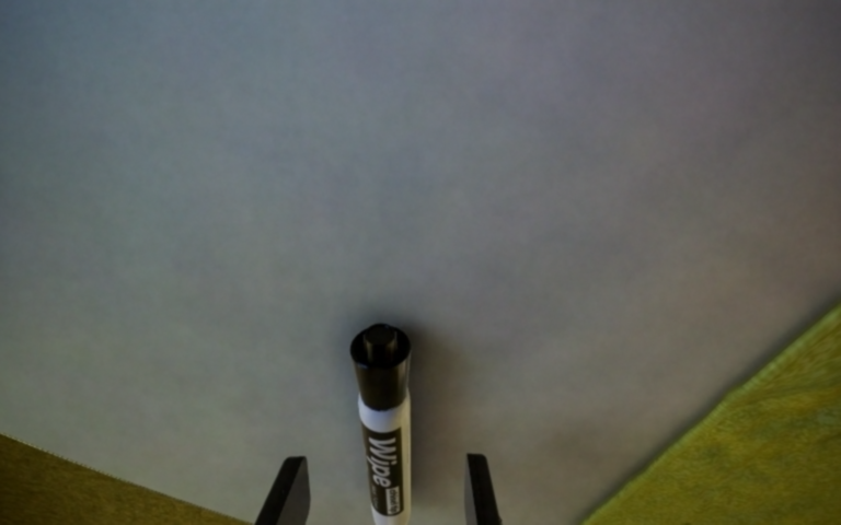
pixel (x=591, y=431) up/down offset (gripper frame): Down 0.014 metres
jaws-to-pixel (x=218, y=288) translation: Left 0.054 metres / up 0.061 metres / forward 0.012 metres
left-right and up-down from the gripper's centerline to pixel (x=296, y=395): Left 0.039 metres / up 0.010 metres
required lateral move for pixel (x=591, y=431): Right
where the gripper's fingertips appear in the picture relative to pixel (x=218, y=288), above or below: Below
